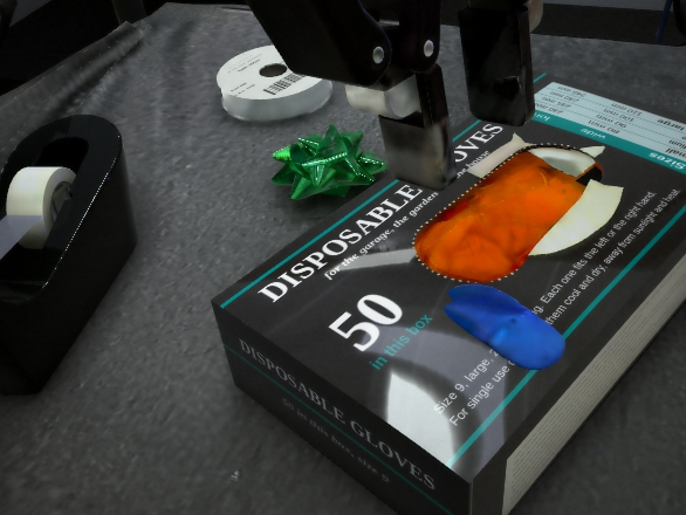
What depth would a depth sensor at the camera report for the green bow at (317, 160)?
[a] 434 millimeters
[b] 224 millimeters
[a] 434 millimeters
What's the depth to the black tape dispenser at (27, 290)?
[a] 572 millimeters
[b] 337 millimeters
[b] 337 millimeters
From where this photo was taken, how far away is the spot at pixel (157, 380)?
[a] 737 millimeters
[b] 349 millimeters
[b] 349 millimeters
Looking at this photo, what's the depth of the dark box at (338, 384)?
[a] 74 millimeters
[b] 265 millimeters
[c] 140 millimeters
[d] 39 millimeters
[b] 265 millimeters
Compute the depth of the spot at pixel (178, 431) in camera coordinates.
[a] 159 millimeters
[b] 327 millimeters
[b] 327 millimeters
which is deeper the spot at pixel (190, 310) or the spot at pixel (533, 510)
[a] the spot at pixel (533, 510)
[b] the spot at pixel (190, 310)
[b] the spot at pixel (190, 310)
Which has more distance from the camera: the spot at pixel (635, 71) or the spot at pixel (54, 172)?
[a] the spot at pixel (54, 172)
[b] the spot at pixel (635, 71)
[b] the spot at pixel (635, 71)
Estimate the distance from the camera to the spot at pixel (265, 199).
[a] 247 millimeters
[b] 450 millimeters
[b] 450 millimeters
